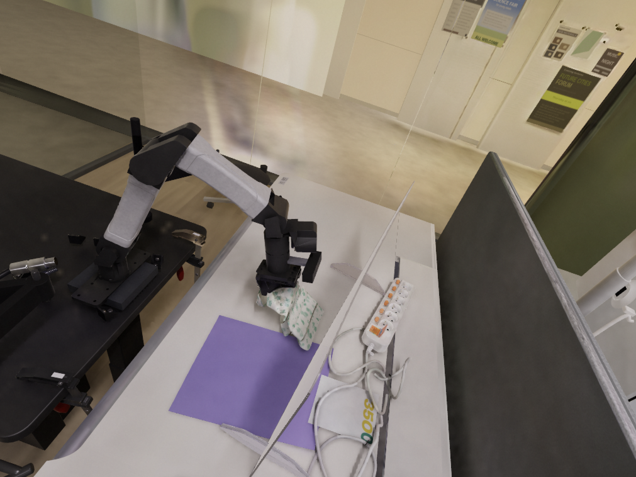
### How far away from the viewer does the green patterned cloth at pixel (297, 320) sit in m? Answer in a sentence.
It's about 0.864 m away.

### Check which of the white cables at pixel (341, 436) and the white power strip at pixel (379, 331) is farther from the camera. Tell me briefly.
Probably the white power strip.

### From the camera, how far is the transparent screen at pixel (259, 443) in m? Answer in a sentence.
It's about 0.637 m away.

### From point (355, 448), how far is the white cables at pixel (341, 436) in m? Answer in a sentence.
It's about 0.039 m.

### Is point (355, 448) or is point (368, 234) the farther one from the camera? Tell me briefly.
Point (368, 234).

### What's the range from the camera to point (558, 348) in m? Tell me briefly.
Somewhere near 0.603 m.

### Looking at this photo, is point (128, 441) or point (507, 326) farther from where the picture was taken? Answer in a sentence.
Point (507, 326) is more distant.

